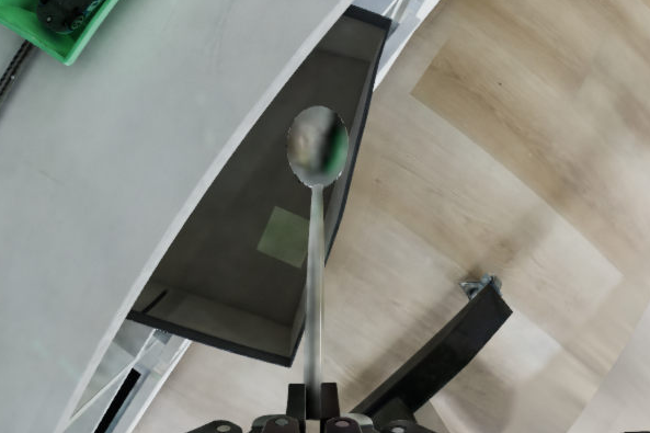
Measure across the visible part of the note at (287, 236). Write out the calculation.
Actual size ≈ 4.9 cm
Endpoints: (278, 259), (297, 214)
Apparent size = √((297 - 278)² + (259 - 214)²) = 49 px
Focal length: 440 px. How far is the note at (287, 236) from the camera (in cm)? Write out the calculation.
Depth = focal length × actual size / apparent size = 440 × 4.9 / 49 = 44.0 cm
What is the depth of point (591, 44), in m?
0.791
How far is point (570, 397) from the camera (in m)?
0.906
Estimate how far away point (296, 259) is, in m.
0.456
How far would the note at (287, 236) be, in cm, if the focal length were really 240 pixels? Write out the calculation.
Depth = focal length × actual size / apparent size = 240 × 4.9 / 49 = 24.0 cm
